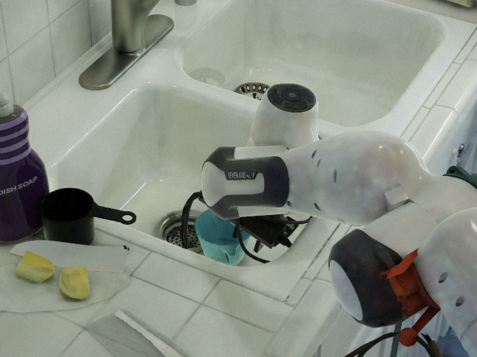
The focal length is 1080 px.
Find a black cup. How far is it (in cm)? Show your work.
Location: (58, 213)
Opposite edges: (39, 211), (133, 223)
Span in the image = √((133 − 39)² + (223 − 211)²) = 95 px
Actual span ≈ 13.8 cm
Distance from the camera = focal length × actual span ÷ span in the image = 1080 × 13.8 ÷ 95 = 156.9 cm
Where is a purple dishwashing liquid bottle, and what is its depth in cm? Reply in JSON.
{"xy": [18, 192], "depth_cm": 149.5}
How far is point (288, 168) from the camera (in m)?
1.275
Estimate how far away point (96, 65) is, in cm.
187.8
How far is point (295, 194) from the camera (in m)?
1.269
